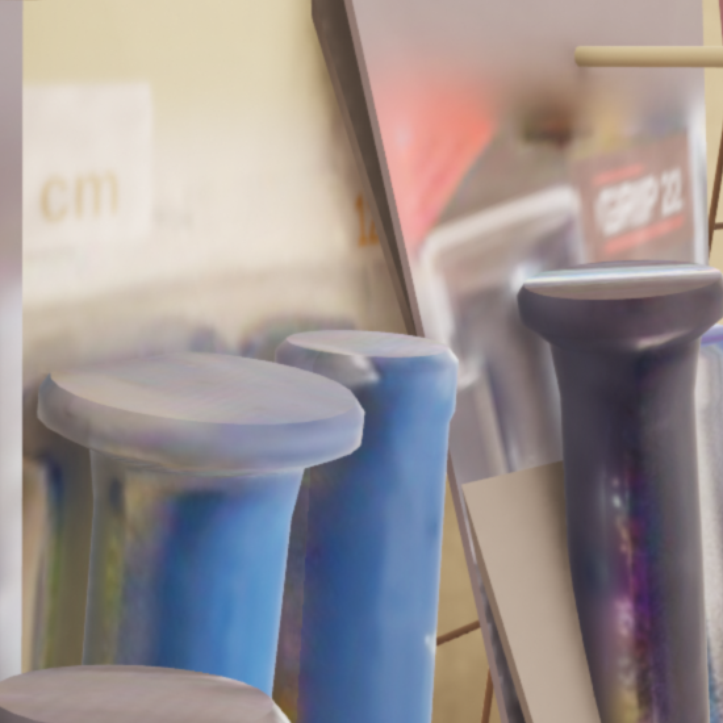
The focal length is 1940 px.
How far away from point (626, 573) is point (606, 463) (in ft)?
0.075

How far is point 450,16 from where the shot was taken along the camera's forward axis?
365mm

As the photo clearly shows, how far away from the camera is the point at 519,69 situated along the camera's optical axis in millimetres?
386

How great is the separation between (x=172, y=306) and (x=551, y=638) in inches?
4.36

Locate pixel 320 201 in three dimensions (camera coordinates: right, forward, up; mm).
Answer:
(-7, 349, 29)

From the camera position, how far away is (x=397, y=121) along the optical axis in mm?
347

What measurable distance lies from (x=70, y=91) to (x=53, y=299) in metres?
0.031

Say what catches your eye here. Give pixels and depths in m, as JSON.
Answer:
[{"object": "display pack", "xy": [530, 186], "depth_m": 0.390}]

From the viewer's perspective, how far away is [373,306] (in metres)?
0.364

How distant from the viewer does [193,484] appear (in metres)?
0.286

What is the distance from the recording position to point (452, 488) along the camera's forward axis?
0.357 metres

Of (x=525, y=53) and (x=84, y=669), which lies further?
(x=525, y=53)

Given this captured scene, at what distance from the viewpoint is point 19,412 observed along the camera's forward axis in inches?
9.06

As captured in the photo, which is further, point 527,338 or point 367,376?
point 527,338

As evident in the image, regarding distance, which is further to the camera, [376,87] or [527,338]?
[527,338]

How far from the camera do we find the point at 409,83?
1.155ft

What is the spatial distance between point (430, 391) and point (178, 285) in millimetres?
45

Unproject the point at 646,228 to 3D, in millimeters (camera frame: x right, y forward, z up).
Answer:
(64, 434, 30)
